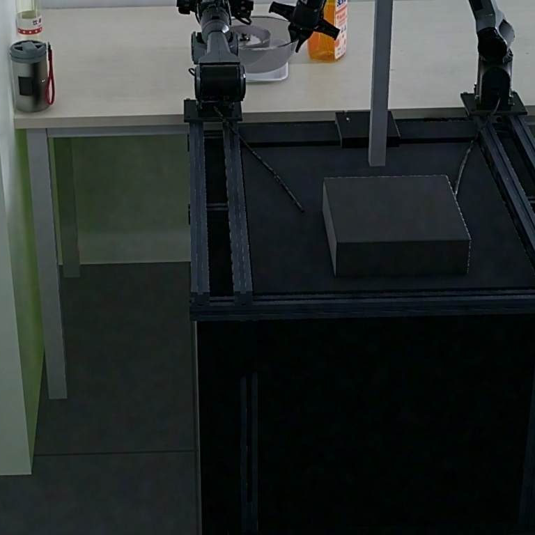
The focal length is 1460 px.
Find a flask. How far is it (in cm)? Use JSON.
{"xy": [25, 53], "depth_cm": 310.9}
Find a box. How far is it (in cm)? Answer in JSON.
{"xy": [384, 224], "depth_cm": 254.0}
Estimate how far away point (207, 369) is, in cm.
251.3
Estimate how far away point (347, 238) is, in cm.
249.6
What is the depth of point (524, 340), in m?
2.502
